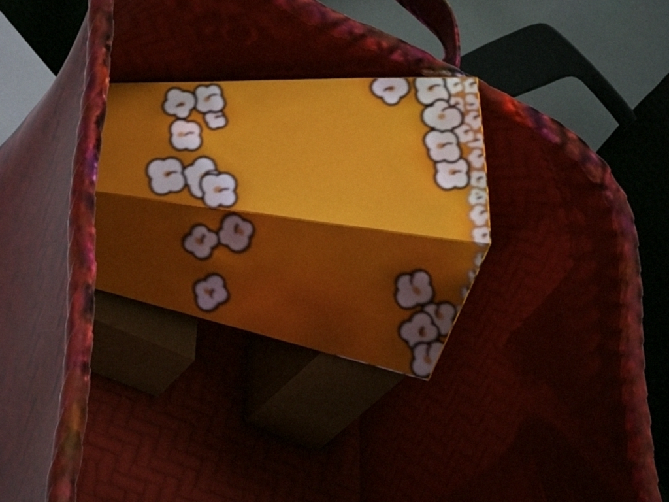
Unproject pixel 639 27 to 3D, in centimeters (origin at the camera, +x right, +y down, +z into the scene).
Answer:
(25.9, -18.9, 152.2)

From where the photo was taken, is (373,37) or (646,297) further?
(646,297)

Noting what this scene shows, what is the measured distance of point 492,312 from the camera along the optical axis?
0.831 m

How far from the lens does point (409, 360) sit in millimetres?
774

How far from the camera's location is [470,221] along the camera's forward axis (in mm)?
721

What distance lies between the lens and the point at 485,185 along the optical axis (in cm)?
73.4

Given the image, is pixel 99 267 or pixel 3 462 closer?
pixel 3 462

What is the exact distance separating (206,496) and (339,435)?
9.3 cm

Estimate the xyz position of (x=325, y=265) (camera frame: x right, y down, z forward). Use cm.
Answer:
(-0.4, 0.6, 73.3)

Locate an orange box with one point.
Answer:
[353,207]

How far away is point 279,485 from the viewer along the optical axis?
0.817m

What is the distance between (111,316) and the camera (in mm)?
766

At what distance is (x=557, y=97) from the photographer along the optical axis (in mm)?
1588

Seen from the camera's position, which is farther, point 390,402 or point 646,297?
point 646,297

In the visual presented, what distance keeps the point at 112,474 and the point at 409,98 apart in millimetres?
204

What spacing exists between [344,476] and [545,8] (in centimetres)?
80.7

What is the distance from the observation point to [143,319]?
0.776 m

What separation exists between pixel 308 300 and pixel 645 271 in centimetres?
69.5
